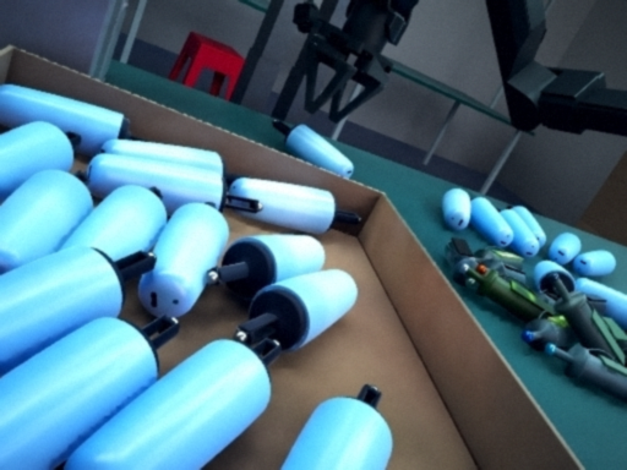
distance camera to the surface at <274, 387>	0.315 meters.
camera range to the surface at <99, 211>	0.328 meters.
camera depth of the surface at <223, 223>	0.383 meters.
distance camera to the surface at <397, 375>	0.382 meters.
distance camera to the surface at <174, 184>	0.418 meters.
